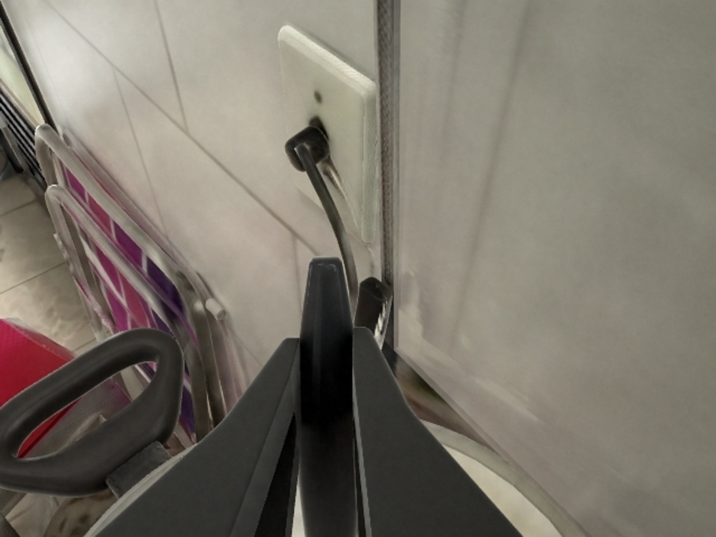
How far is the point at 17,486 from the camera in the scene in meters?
0.171

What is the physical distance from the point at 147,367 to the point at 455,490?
817mm

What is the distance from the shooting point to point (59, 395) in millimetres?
188

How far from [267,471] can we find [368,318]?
0.751 ft

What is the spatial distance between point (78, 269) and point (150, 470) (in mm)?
1042

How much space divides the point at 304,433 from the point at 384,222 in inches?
6.64

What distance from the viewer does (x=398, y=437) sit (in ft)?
0.256

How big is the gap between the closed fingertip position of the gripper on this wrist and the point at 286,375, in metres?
0.022

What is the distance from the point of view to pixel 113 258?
836 millimetres

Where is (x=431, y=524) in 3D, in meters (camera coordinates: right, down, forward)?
(0.008, 0.027, 0.062)

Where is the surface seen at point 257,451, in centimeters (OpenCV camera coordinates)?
(-1.3, 2.5, 8.0)

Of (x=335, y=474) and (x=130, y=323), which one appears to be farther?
(x=130, y=323)

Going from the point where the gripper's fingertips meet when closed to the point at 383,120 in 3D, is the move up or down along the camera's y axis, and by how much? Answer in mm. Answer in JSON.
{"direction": "up", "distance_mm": 77}

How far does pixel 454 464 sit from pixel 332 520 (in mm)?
69

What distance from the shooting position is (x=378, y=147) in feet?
0.818

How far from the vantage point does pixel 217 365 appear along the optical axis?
0.822 metres

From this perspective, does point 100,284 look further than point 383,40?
Yes

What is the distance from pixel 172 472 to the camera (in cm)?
7.5

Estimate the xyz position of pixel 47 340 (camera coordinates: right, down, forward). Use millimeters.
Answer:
(-503, 117, 963)

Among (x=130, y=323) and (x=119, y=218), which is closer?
(x=119, y=218)

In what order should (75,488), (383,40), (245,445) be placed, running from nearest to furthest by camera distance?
(245,445)
(75,488)
(383,40)

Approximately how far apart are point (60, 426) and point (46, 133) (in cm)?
43.5

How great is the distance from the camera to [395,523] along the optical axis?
0.204 ft

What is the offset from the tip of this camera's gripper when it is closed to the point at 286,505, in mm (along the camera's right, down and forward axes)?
(-6, 24, -17)

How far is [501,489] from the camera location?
172mm

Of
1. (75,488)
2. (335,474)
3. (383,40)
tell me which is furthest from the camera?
(383,40)

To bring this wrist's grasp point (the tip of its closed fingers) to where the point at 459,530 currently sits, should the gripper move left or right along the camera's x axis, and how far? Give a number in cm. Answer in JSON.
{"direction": "right", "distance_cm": 1.7}
